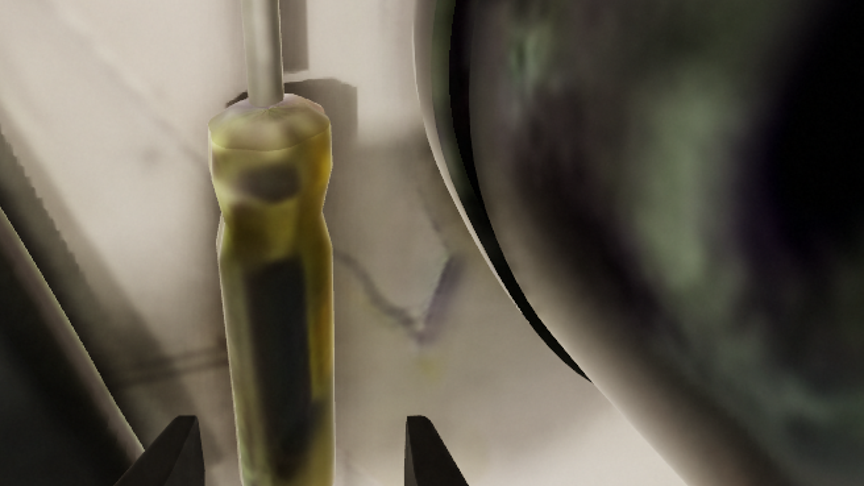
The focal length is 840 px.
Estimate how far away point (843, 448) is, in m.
0.075
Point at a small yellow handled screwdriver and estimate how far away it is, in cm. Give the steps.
Position in the image: (254, 258)
Endpoints: (209, 167), (331, 166)
Apparent span = √((331 - 209)² + (167 - 166)²) = 122 px
True span ≈ 1.9 cm
Distance = focal length · true span / apparent span = 840 · 1.9 / 122 = 13.1 cm
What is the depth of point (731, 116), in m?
0.081
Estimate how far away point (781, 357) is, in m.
0.078
